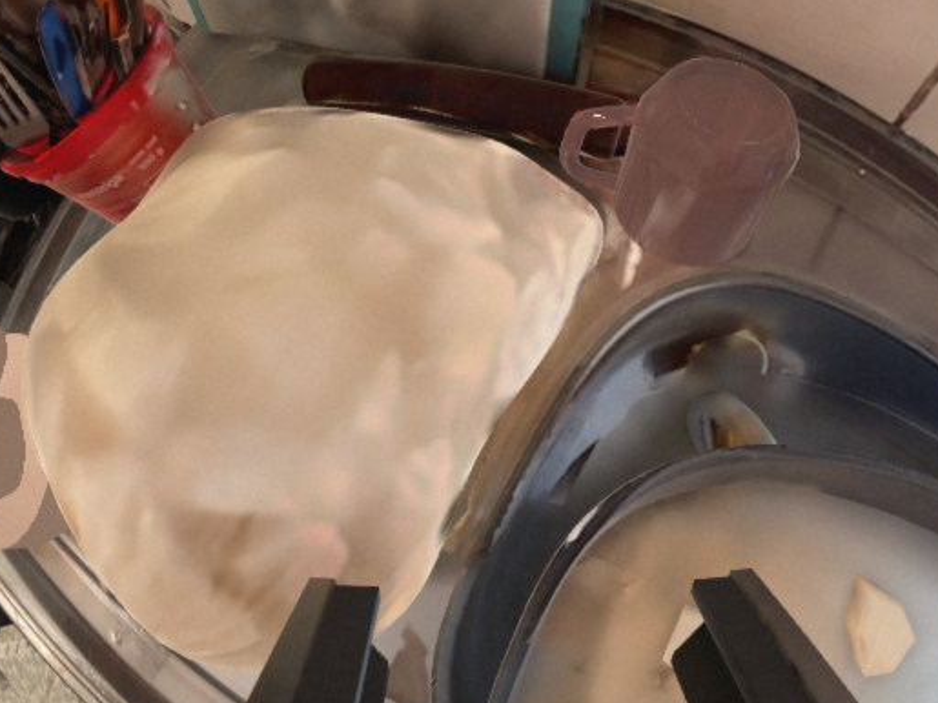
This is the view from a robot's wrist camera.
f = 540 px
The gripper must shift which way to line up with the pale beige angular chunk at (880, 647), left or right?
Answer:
right
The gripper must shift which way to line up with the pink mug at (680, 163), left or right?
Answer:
right
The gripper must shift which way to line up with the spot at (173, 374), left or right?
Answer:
left
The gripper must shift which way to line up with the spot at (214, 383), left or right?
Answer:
left
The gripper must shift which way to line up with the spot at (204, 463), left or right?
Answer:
left
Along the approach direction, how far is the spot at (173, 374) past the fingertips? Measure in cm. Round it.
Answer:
approximately 3 centimetres
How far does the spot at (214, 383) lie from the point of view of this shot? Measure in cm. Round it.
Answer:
approximately 11 centimetres
